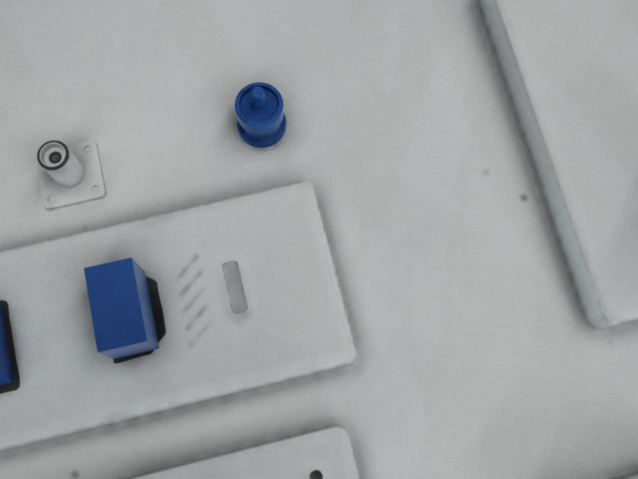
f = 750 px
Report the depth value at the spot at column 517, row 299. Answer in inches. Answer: 8.2 in
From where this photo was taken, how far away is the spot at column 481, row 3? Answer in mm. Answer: 228 mm
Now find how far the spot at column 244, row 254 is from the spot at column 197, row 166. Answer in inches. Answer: 1.3 in
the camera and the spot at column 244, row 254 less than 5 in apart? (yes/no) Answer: no
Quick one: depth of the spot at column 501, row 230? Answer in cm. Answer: 21.3 cm
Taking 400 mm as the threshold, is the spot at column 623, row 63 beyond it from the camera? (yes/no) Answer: no
